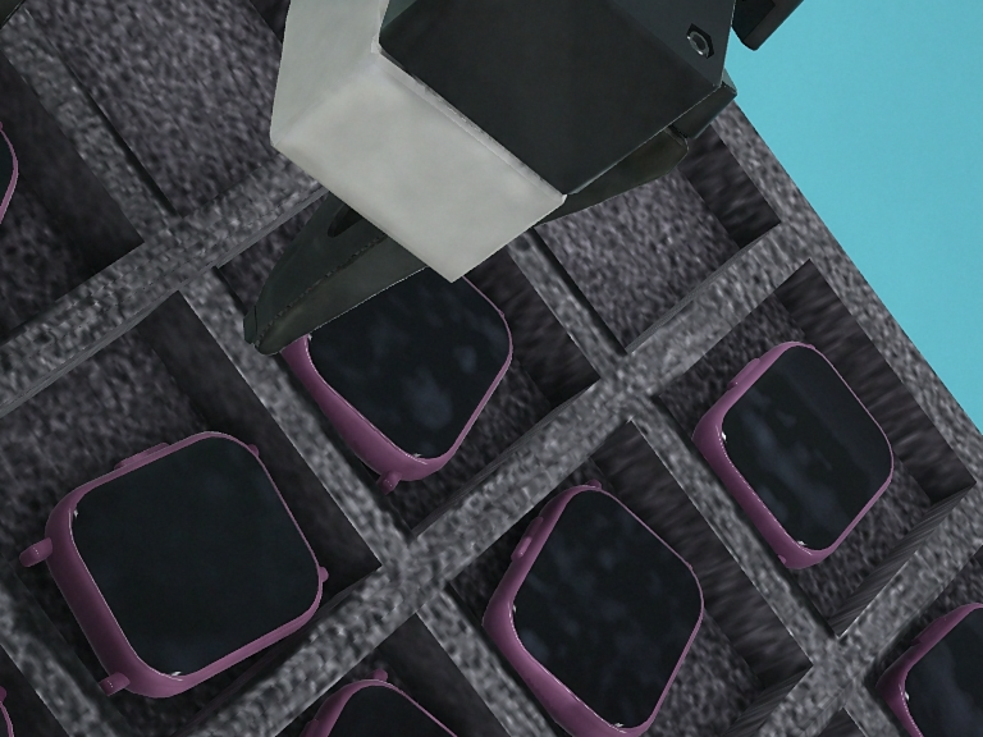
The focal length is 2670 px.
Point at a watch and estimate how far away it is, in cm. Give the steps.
Pixel: (174, 614)
Opposite edges: (116, 465), (230, 666)
Apparent size = √((230 − 116)² + (666 − 465)²) = 231 px
Actual size ≈ 3.8 cm
Distance = focal length × actual size / apparent size = 2670 × 3.8 / 231 = 43.9 cm
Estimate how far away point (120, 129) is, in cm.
48.7
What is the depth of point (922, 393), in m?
0.565
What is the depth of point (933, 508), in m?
0.570
